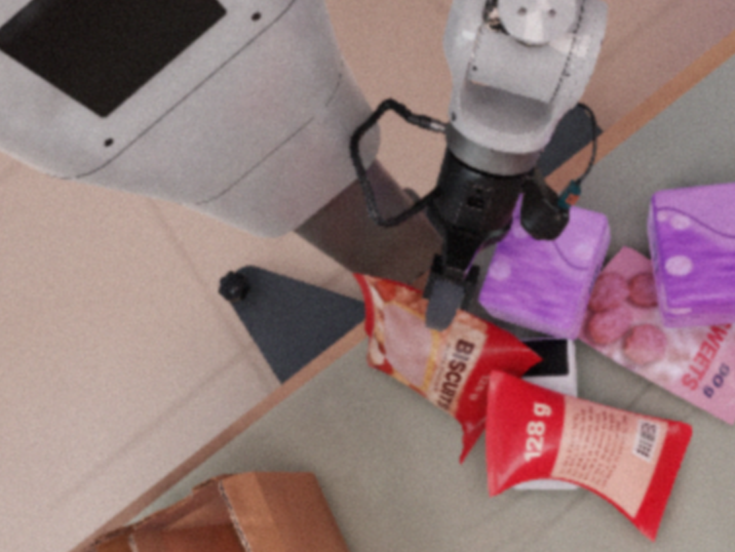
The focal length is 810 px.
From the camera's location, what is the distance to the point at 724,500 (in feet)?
2.397

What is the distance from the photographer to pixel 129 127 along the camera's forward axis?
17.99 inches

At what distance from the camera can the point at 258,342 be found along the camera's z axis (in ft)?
5.496

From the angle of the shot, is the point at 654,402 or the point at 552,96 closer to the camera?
the point at 552,96

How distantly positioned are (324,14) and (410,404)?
1.517 ft

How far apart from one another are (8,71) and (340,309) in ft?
4.146

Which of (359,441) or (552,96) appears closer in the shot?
(552,96)

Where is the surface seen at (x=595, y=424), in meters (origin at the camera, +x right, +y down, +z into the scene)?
(0.208, 0.135, 0.726)

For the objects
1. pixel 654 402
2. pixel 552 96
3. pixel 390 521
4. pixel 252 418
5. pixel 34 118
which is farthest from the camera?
pixel 252 418

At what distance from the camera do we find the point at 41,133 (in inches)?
16.78

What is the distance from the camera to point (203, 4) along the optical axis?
1.366ft

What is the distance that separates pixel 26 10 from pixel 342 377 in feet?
1.905

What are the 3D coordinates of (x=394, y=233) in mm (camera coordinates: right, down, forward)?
(29, -45, 846)

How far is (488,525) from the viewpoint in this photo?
0.796 meters

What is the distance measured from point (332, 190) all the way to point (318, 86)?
0.141 m

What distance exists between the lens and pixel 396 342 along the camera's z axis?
81.8cm

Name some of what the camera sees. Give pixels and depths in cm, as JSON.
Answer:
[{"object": "red snack bag", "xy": [638, 449], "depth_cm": 72.6}]

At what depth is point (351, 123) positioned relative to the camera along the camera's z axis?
61.0cm
